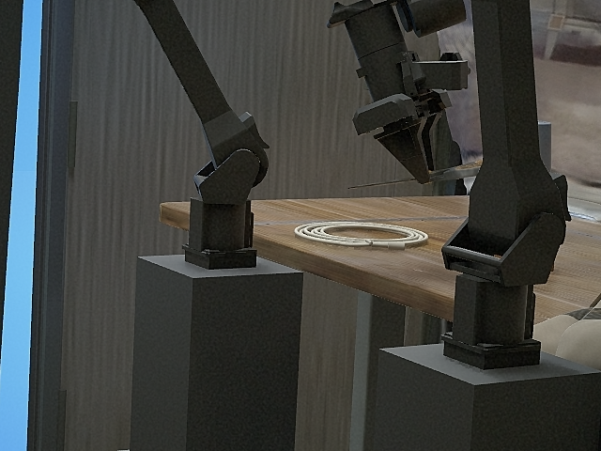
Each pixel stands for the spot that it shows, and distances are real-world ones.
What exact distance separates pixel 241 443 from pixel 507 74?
632 millimetres

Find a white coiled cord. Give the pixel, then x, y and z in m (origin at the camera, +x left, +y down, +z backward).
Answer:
(409, 234), at (-0.141, 0.012, -2.107)

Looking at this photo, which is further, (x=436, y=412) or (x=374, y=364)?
(x=374, y=364)

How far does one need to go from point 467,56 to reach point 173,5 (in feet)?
3.313

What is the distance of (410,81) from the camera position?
1.803 metres

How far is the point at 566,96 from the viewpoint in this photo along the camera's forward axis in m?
2.503

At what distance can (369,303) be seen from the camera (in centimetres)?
250.5

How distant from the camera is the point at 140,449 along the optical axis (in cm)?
188.7

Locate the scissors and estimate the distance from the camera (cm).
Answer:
(457, 174), 180.2 cm

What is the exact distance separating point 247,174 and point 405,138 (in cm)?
18.0

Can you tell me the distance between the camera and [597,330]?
1480 mm

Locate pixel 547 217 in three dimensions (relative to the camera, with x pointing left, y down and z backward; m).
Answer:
(-0.209, -0.007, -1.389)

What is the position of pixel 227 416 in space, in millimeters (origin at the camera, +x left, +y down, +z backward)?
(81, 212, -1810)

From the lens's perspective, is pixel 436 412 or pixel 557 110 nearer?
pixel 436 412

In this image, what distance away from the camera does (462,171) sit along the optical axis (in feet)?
5.892

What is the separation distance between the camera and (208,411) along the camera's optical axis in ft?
5.890

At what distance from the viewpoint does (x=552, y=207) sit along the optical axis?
4.594ft

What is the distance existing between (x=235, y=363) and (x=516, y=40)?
0.588 meters
